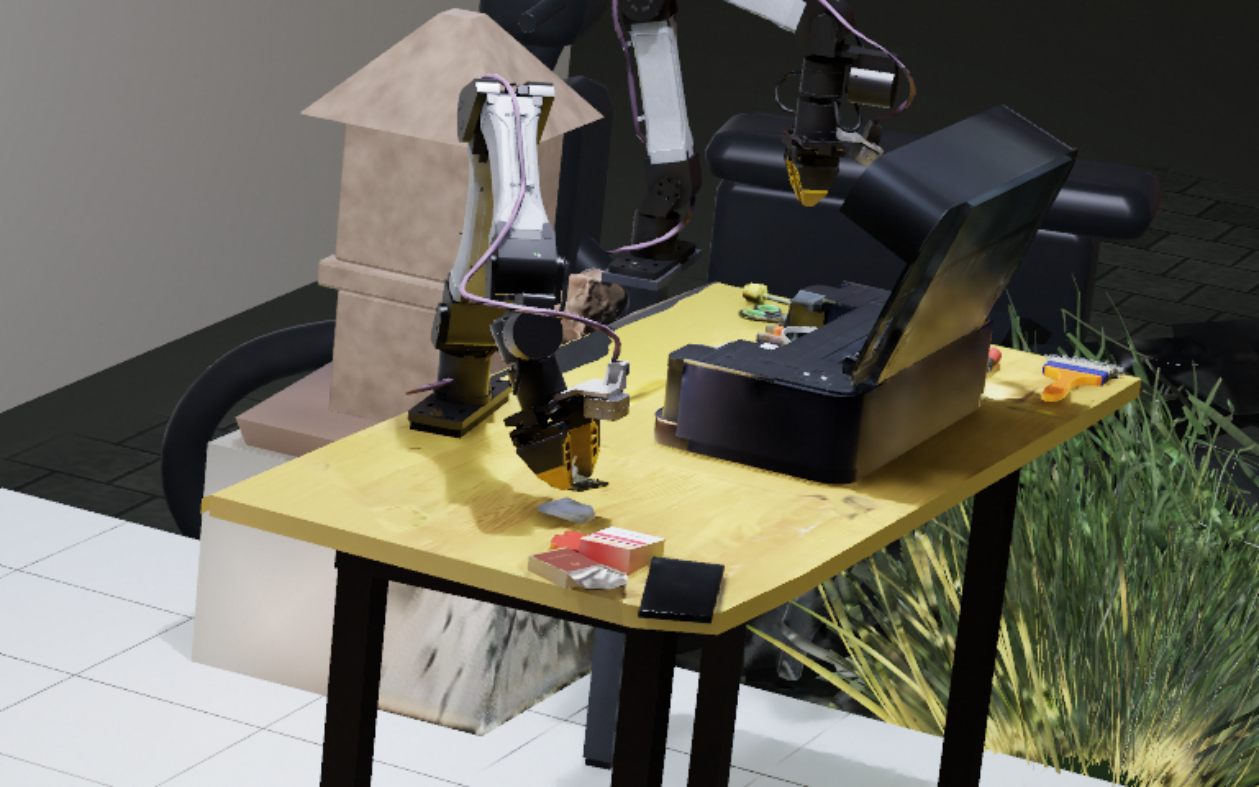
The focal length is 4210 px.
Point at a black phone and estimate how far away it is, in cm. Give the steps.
Location: (677, 594)
Opposite edges: (644, 586), (717, 595)
Span in the image = √((717 - 644)² + (595 - 586)²) = 74 px
Real span ≈ 7.9 cm
Depth = focal length × real span / span in the image = 4210 × 7.9 / 74 = 449.4 cm
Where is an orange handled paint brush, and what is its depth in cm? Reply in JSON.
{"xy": [1081, 369], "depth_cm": 545.4}
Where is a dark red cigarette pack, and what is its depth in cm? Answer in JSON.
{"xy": [558, 568], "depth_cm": 448.3}
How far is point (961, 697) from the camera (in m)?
5.549
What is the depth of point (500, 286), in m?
4.670
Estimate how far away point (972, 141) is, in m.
5.017
